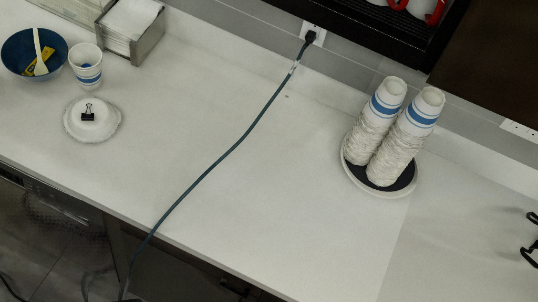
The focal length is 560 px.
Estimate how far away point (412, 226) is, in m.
1.528
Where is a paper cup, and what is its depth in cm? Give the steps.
Location: (85, 54)
Edges: (67, 56), (102, 56)
Span in the image = 102 - 67 = 35 px
Actual span ~ 8.8 cm
Distance = focal length * actual span / span in the image = 560 * 8.8 / 35 = 140.8 cm
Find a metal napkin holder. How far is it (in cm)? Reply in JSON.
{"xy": [136, 55], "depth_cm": 161.3}
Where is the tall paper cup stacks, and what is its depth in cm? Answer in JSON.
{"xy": [380, 110], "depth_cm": 136.5}
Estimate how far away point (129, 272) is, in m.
1.608
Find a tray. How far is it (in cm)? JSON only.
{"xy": [399, 189], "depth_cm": 155.1}
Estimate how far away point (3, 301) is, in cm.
208.5
